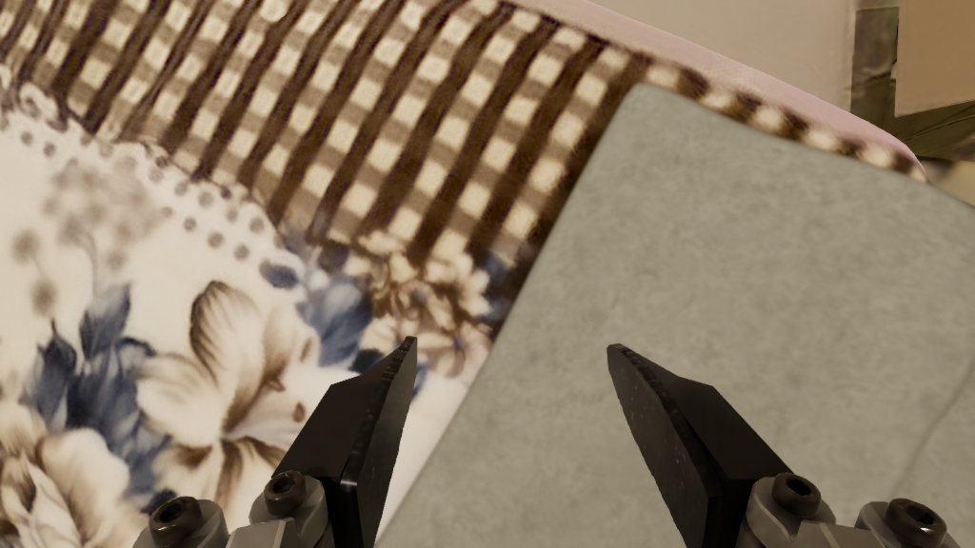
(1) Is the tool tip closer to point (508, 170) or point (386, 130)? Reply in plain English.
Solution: Point (508, 170) is closer.
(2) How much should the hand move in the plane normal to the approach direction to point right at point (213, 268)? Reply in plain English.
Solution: Go 17.8 centimeters left and 1.4 centimeters down.
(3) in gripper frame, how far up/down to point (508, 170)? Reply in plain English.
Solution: It's 4.6 centimeters up.
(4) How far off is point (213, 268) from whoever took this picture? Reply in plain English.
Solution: 25.0 centimeters, roughly.
